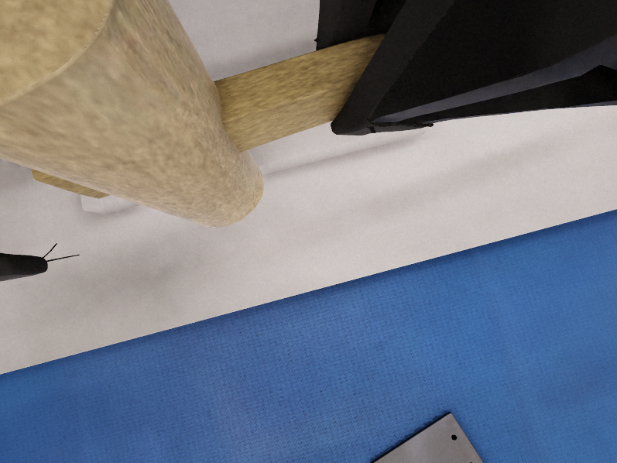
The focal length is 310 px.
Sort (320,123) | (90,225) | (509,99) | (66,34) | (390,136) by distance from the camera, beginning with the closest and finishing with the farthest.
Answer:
(66,34), (509,99), (320,123), (390,136), (90,225)

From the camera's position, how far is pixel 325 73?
8.7 centimetres

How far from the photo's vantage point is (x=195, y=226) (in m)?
0.20

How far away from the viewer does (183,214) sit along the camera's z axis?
0.359 ft

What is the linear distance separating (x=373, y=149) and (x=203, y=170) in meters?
0.14

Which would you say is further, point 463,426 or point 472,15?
point 463,426

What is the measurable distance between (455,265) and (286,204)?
122 mm

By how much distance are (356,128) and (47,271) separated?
0.742ft

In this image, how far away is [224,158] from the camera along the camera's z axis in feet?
0.30

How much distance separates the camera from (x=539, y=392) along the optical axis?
7.50 inches

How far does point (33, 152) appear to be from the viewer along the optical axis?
0.162ft

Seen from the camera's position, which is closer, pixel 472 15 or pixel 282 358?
pixel 472 15

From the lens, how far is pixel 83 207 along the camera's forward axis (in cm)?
19.4

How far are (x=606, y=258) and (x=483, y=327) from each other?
9.6cm

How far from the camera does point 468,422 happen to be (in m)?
0.19

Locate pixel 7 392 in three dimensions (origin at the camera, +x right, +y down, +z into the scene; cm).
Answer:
(-20.3, 10.9, 22.0)

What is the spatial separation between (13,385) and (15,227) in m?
0.11

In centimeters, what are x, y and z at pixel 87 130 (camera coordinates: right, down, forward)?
(-3.3, -1.5, 4.9)

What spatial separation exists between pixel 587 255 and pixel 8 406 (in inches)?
15.92

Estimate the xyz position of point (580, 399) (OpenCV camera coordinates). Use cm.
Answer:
(17.7, 11.0, 18.8)

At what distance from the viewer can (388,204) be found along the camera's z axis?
0.20m

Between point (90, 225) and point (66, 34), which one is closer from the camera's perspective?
point (66, 34)

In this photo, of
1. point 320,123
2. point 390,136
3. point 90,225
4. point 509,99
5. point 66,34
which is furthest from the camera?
point 90,225
